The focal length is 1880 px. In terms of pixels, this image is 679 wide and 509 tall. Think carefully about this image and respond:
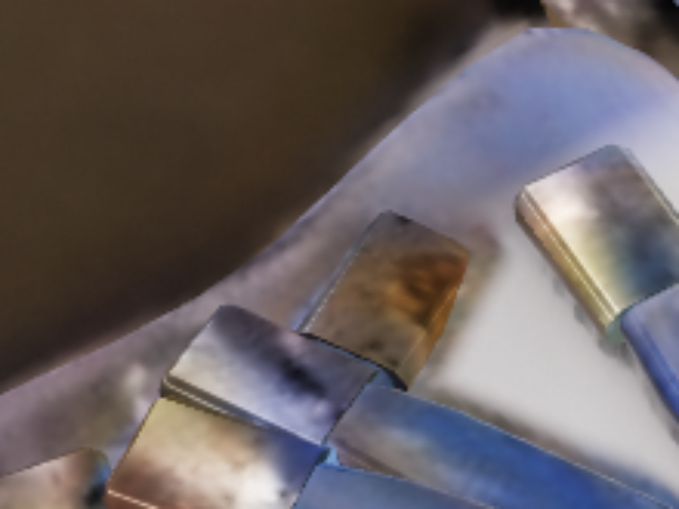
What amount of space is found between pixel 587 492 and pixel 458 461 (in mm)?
12

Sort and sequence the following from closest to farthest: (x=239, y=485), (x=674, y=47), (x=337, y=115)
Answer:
(x=239, y=485), (x=337, y=115), (x=674, y=47)

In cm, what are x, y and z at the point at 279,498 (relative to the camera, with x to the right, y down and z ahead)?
(-0.5, 2.2, 17.1)

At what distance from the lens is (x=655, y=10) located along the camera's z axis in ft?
1.32

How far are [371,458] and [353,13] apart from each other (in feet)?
0.14

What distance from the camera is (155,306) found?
0.19 metres

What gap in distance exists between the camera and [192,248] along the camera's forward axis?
192 mm

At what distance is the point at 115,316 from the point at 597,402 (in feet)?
0.16

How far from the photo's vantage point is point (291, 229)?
19.6 cm

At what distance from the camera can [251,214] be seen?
194 millimetres

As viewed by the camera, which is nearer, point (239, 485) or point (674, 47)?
point (239, 485)

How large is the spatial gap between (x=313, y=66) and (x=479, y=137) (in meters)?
0.02

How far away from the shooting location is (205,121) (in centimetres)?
18.4

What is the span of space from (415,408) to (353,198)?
0.03 m

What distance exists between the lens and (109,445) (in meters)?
0.18

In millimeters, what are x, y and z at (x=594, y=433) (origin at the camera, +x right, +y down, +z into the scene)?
(24, 17, 177)

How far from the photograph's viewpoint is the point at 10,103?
171 millimetres

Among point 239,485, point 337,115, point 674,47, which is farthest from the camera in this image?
point 674,47

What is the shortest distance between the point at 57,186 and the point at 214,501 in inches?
1.32

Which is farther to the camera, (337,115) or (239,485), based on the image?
(337,115)

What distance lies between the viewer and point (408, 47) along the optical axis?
0.632ft

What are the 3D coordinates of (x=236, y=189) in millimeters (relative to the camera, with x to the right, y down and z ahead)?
(-10, -7, 191)
